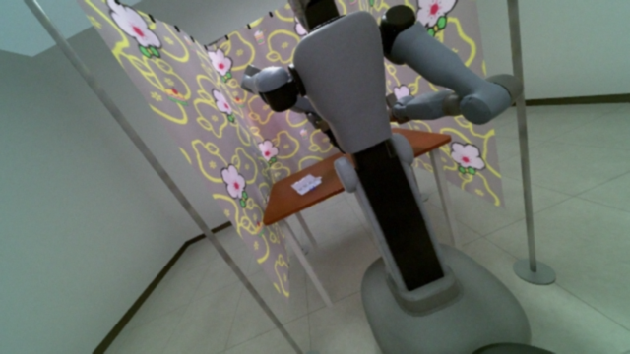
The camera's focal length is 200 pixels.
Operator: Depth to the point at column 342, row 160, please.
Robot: Roughly 72.1 centimetres.
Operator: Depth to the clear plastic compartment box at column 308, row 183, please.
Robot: Roughly 110.5 centimetres.
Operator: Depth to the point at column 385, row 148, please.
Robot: Roughly 67.9 centimetres.
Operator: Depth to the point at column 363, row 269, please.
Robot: Roughly 137.4 centimetres.
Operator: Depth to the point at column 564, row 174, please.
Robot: Roughly 136.8 centimetres.
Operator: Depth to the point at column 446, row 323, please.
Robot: Roughly 70.2 centimetres.
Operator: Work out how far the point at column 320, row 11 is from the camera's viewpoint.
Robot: Roughly 55.1 centimetres.
